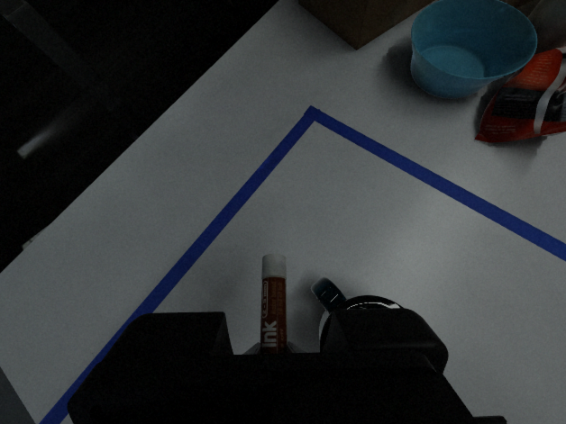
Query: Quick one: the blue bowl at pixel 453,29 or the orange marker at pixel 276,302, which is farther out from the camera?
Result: The blue bowl lies farther out.
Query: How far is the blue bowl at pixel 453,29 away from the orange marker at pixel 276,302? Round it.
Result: It comes to 56 cm.
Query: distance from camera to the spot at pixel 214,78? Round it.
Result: About 47 cm from the camera.
